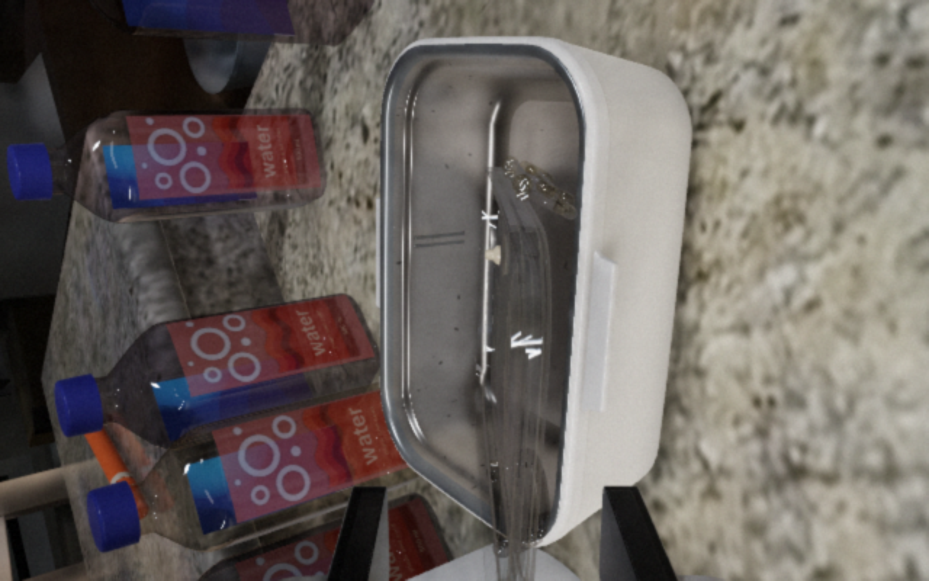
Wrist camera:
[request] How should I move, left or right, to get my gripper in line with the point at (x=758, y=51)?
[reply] Right
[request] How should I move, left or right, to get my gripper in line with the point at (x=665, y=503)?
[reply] Right
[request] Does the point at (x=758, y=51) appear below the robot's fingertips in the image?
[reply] No
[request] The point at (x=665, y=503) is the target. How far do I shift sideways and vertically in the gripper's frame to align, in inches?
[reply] Right by 2.9 inches / down by 2.8 inches
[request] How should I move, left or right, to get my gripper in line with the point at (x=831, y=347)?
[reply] Right
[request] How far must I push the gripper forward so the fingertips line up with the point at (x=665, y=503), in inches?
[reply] Approximately 5.2 inches
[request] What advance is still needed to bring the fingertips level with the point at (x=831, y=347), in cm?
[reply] Approximately 8.6 centimetres
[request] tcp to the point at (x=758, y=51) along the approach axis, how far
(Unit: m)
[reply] Approximately 0.116 metres
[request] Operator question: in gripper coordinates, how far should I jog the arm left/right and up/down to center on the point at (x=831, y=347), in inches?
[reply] Right by 4.4 inches / up by 0.4 inches
